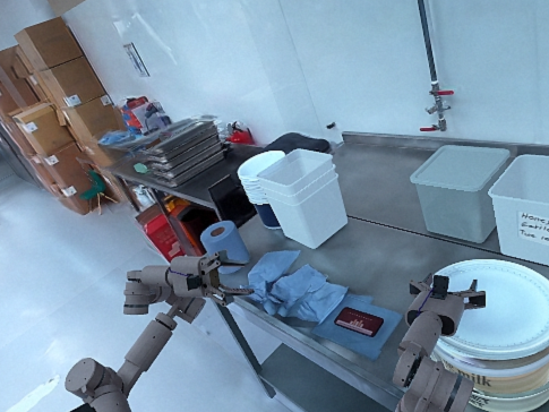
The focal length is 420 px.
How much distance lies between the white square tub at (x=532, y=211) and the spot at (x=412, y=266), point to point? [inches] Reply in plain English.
Best guess: 16.1 inches.
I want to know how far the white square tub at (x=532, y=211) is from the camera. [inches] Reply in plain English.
About 43.0 inches from the camera.
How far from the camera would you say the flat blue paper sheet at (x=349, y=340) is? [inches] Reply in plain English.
Close to 47.4 inches.
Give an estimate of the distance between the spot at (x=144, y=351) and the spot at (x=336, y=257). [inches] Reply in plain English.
roughly 29.0 inches
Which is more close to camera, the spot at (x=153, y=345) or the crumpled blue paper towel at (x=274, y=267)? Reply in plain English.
The spot at (x=153, y=345).
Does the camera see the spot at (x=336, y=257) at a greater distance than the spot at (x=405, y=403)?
Yep
